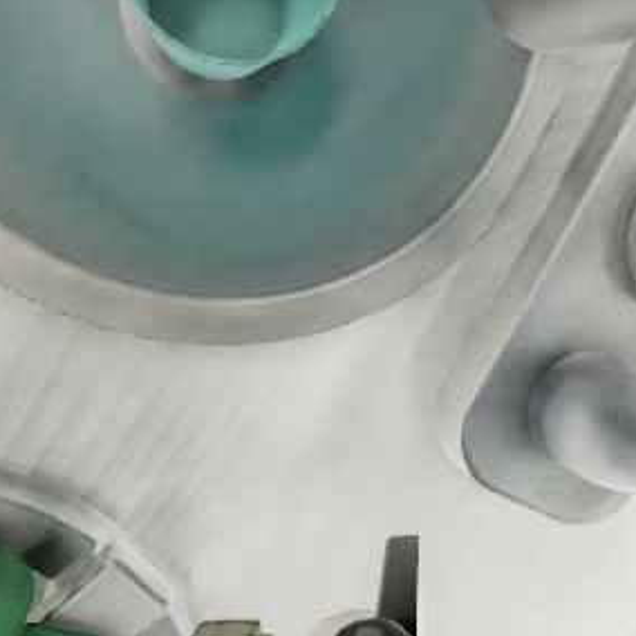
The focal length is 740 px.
I want to know how far the surface at <401, 189> is from the surface at <298, 307>. Report lengths in inches. Leave out the unit. 1.9
Does the gap between the lens and the surface at <135, 251> exceed 18 inches? Yes or no? No.
For the surface at <484, 574> and the surface at <298, 307>, whose distance to the camera is larger? surface at <484, 574>
What's the distance to the surface at <401, 189> from the camera position, in inches? Leave out the unit. 7.8
depth from camera for the surface at <5, 278>
Report lengths in inches. Leave out the unit. 6.4
Depth of the surface at <204, 345> from the viewer, in inches? Leave out the unit. 6.9
Estimate the distance between the camera and the surface at <406, 384>. Report lengths in inches. Leave out the unit. 7.3
